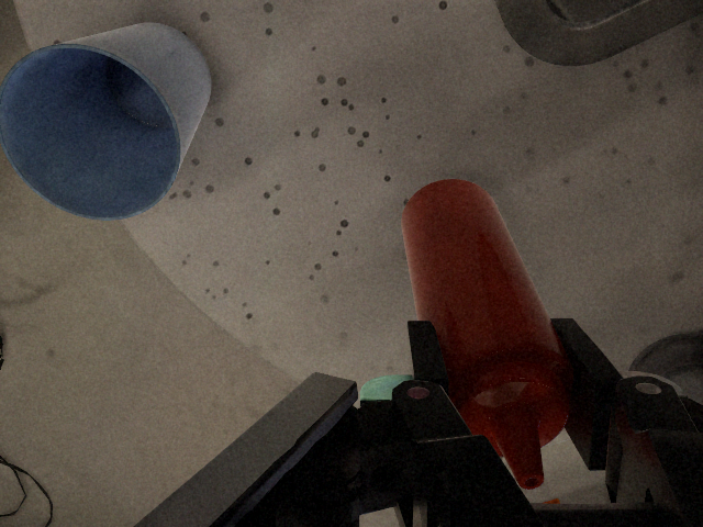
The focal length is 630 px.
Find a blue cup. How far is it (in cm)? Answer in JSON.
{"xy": [99, 103], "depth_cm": 21.7}
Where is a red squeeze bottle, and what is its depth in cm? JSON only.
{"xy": [499, 340], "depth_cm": 14.1}
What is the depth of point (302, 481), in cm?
10.5
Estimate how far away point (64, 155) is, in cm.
19.1
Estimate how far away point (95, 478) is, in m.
1.15
